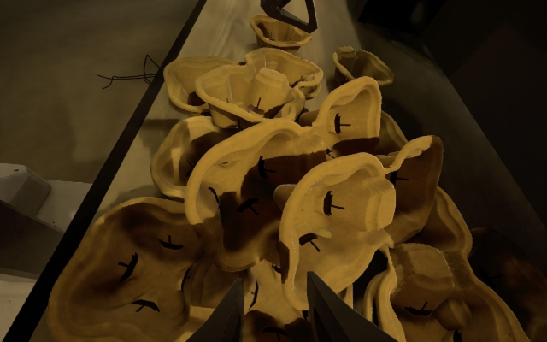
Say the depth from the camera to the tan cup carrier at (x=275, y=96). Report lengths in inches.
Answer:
10.4in.
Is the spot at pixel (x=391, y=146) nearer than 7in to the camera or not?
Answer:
No.
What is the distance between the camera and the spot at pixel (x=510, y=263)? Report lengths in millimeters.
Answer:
239mm.
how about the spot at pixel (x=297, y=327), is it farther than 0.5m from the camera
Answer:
No.
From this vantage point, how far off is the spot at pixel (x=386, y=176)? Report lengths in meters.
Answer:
0.255m.
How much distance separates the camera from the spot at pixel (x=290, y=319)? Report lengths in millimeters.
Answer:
200mm.
